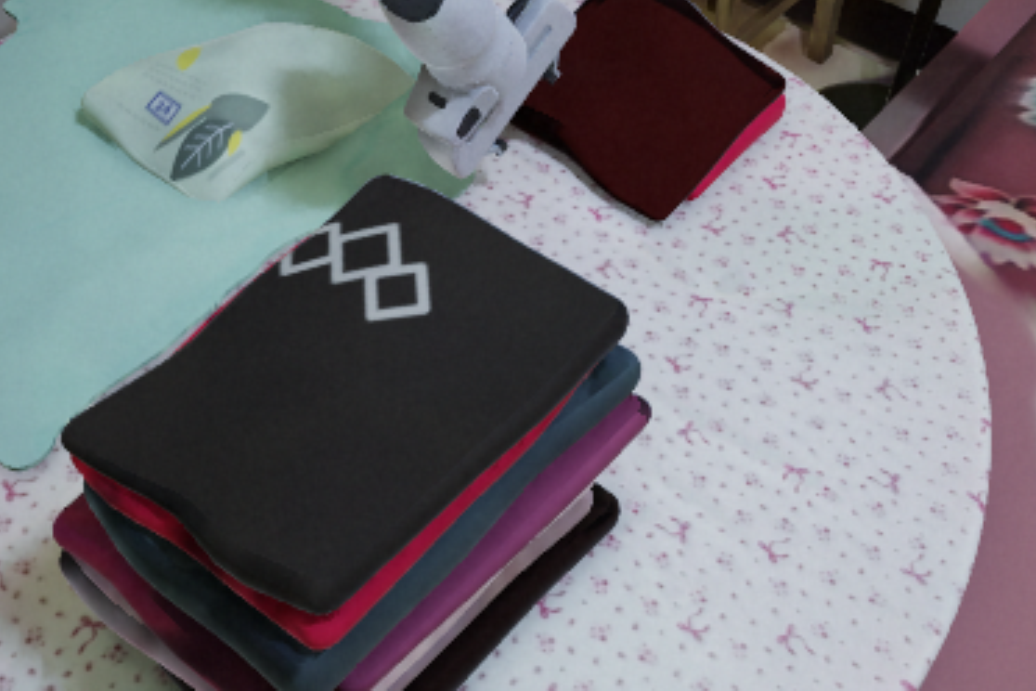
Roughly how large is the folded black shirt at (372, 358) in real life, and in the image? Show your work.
Physical size ≈ 31.1 cm
Edge pixels: (186, 532), (507, 234)
Size in pixels = √((507 - 186)² + (532 - 234)²) = 438 px
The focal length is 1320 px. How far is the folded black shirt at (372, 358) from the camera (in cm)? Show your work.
Depth = focal length · physical size / size in pixels = 1320 · 31.1 / 438 = 93.7 cm
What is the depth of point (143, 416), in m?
0.889
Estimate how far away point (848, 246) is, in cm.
136.4
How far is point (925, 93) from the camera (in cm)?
172.8
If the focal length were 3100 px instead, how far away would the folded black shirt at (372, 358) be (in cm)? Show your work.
Depth = focal length · physical size / size in pixels = 3100 · 31.1 / 438 = 220.1 cm
